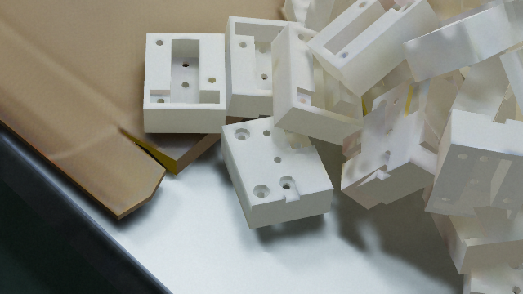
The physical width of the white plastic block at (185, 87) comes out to 27 millimeters.
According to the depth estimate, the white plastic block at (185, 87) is 362 millimeters from the camera.
